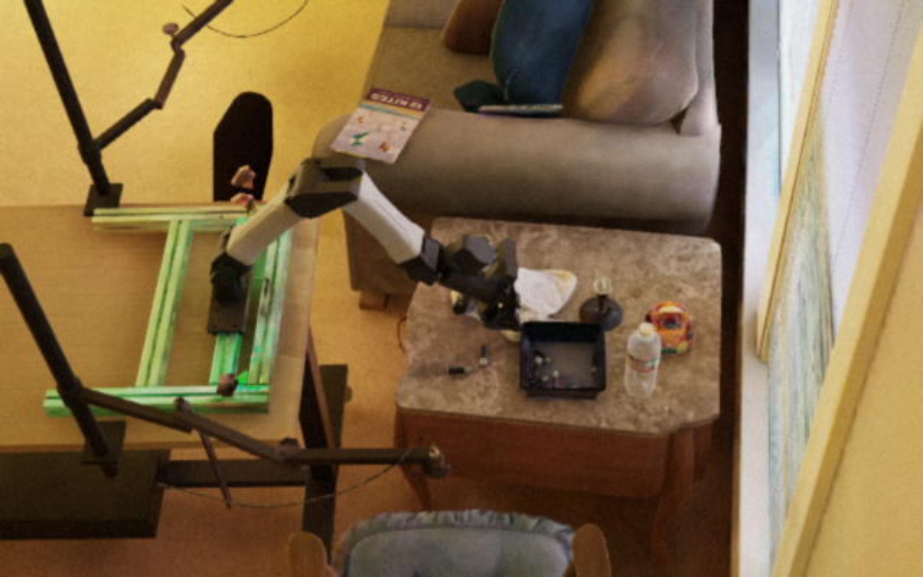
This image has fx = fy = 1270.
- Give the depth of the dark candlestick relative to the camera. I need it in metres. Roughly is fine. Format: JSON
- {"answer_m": 2.7}
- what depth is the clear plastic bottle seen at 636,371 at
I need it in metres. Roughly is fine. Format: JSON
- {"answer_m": 2.5}
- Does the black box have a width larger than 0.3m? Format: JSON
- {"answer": false}
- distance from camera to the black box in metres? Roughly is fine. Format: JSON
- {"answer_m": 2.6}
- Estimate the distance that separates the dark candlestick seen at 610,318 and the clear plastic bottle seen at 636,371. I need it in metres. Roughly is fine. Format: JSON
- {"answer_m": 0.2}
